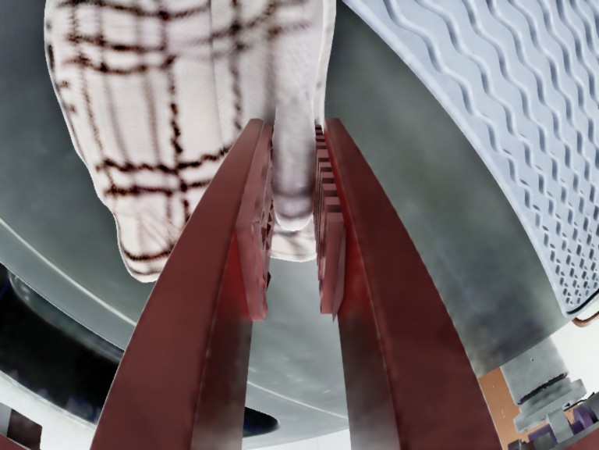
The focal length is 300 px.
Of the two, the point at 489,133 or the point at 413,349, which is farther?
the point at 489,133

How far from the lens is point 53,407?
0.402 metres

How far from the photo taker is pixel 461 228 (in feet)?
0.488

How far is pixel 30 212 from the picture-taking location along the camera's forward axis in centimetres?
13.1

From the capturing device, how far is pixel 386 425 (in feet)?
0.065

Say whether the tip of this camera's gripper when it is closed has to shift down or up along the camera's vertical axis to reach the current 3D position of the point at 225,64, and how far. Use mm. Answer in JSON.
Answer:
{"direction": "up", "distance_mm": 27}

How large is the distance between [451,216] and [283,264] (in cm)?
9.3

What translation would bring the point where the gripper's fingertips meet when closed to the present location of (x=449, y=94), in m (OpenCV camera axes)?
(0.063, -0.036, 0.028)

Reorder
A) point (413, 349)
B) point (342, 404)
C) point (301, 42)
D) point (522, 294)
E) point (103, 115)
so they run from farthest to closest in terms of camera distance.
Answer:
point (342, 404) → point (522, 294) → point (103, 115) → point (301, 42) → point (413, 349)

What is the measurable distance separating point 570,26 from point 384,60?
10.1 centimetres

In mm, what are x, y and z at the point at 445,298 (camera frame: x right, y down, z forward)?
(99, 49, 183)

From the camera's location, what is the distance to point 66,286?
6.63 inches

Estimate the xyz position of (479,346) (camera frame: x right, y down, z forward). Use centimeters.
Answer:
(17.0, 11.5, 23.4)

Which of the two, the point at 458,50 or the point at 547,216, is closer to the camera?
the point at 458,50

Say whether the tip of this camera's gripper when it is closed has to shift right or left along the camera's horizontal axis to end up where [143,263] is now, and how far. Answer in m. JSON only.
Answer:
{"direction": "left", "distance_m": 0.061}

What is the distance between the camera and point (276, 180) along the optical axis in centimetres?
6.1

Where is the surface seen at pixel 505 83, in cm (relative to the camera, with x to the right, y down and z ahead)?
(9.1, -6.2, 10.0)

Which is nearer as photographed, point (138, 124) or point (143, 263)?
point (138, 124)

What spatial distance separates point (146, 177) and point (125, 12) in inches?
2.31

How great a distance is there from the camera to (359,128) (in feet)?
0.381

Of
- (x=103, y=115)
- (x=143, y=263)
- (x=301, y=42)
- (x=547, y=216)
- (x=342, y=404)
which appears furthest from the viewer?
(x=342, y=404)

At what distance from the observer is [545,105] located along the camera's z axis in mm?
102

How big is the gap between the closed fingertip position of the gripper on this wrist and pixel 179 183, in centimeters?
4.8

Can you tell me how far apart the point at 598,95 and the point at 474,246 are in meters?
0.122

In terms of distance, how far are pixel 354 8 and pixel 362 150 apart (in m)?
0.058

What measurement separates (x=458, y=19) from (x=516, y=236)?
133mm

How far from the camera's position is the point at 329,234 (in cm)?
4.0
